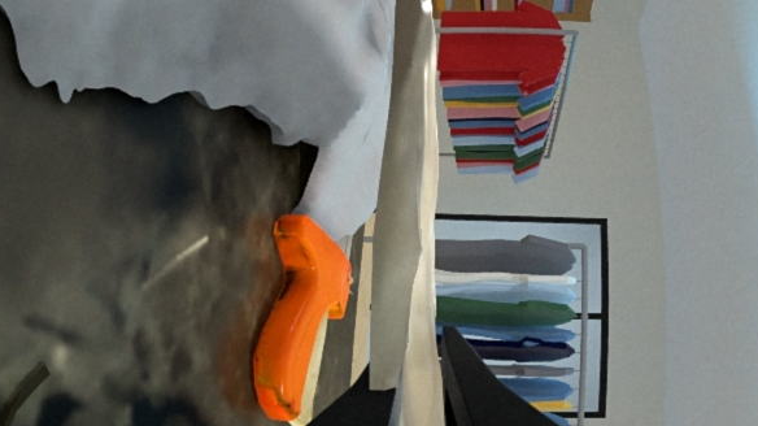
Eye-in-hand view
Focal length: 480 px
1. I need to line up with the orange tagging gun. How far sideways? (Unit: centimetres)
6.9 centimeters to the left or so.
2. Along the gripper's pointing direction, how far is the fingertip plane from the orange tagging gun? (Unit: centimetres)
14.4 centimeters forward.
